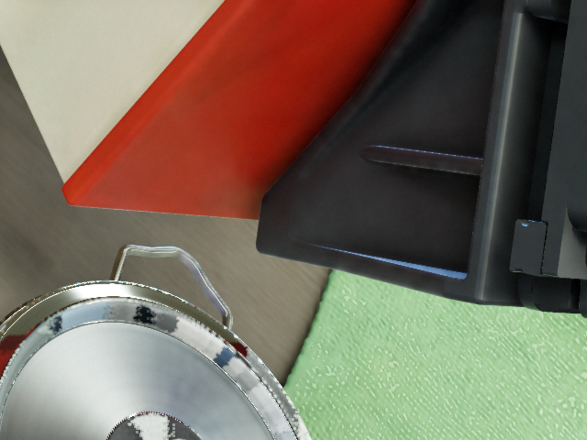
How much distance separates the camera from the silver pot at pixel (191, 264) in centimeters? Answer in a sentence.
The distance between the lens and the silver pot at pixel (191, 264) is 47.8 cm.
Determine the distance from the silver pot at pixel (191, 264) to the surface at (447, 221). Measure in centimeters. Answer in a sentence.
As the crow flies, the silver pot at pixel (191, 264) to the surface at (447, 221) is 11.4 cm.
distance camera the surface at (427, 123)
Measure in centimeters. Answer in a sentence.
Looking through the camera, the surface at (427, 123) is about 38.3 cm away.
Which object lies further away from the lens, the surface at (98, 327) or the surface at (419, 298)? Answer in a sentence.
Between the surface at (98, 327) and the surface at (419, 298), the more distant from the lens is the surface at (419, 298).
